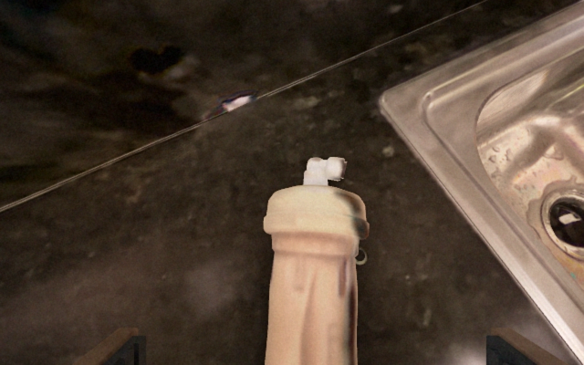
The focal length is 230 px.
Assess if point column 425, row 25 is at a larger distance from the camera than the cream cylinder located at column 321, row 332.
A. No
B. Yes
B
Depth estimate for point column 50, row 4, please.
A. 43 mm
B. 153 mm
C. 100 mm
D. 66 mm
C
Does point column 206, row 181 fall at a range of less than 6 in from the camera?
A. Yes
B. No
B
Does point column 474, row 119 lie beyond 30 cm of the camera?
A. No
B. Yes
A
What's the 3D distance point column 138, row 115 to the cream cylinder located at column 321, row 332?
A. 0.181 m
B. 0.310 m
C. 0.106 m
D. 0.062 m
A
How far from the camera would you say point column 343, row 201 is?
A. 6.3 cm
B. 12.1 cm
B
